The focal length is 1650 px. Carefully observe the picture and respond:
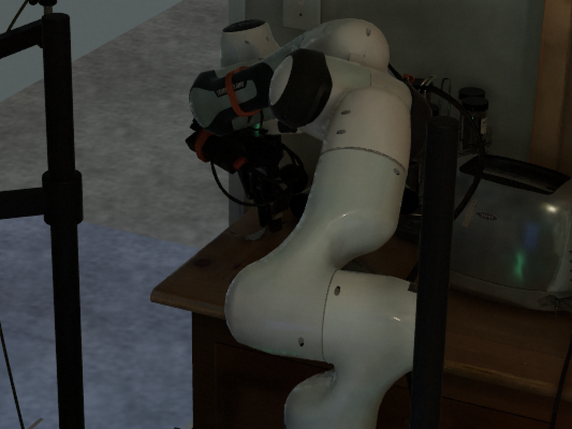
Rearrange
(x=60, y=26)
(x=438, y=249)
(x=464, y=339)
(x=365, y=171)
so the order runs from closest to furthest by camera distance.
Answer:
(x=438, y=249) < (x=60, y=26) < (x=365, y=171) < (x=464, y=339)

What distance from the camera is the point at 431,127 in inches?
58.25

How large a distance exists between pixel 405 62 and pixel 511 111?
0.196m

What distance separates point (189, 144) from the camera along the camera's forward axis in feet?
8.610

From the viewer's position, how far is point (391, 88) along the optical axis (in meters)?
2.111

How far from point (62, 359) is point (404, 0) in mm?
1052

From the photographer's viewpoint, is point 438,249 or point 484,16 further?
point 484,16

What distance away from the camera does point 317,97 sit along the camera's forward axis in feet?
6.725

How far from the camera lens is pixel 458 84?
8.906 feet

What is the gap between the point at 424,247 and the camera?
152.9cm

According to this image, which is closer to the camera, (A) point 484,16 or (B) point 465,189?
(B) point 465,189

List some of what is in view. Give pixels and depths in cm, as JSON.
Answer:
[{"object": "power cord", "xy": [555, 409], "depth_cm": 226.2}]

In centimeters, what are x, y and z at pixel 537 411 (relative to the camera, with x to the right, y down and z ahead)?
(36.0, 28.2, 236.2)

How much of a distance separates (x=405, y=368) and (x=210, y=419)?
78.9 cm

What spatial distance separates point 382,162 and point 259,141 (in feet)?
2.155

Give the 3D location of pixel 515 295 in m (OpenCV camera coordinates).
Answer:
(0.343, 0.121, 2.461)

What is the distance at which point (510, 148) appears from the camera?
8.917 ft

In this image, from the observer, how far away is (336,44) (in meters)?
2.163
